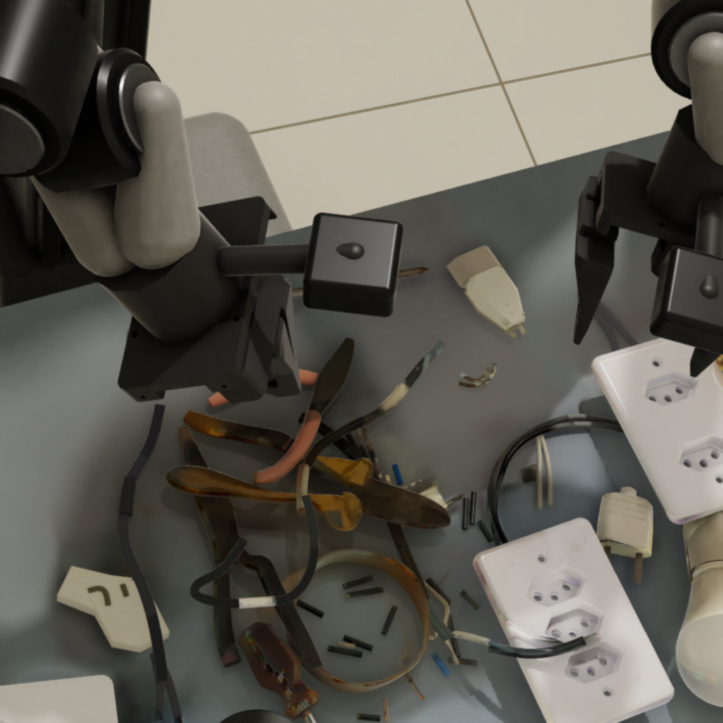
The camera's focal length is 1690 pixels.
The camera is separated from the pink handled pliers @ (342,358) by 104 cm.
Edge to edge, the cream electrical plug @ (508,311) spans 3 cm.
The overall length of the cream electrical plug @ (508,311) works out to 6 cm.
